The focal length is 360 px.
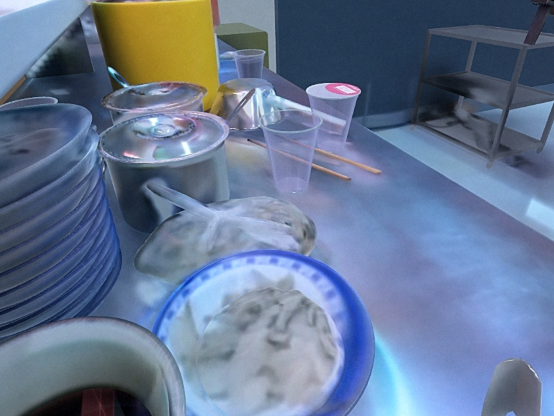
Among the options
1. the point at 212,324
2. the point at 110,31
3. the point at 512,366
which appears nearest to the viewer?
the point at 512,366

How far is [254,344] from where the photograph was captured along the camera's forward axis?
0.972 feet

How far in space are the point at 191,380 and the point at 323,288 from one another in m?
0.137

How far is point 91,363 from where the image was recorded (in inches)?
10.77

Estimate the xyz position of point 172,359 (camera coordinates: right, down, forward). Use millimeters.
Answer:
(-67, 95, 242)

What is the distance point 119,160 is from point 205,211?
0.399ft

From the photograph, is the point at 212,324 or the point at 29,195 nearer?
the point at 29,195

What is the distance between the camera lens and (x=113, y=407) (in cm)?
26.9

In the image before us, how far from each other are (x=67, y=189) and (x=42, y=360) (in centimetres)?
11.9

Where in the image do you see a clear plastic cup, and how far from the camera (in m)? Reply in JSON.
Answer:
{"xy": [335, 127], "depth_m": 0.640}

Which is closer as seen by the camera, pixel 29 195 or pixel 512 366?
pixel 512 366

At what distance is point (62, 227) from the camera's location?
273mm

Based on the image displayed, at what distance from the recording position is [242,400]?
0.891ft

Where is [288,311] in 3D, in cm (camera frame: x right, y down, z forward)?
(1.0, 8.8, 32.3)

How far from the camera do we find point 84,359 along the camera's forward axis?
0.272 metres

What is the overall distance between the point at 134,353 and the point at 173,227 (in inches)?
6.05

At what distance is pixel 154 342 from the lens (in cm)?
25.2

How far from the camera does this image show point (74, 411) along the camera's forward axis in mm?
268
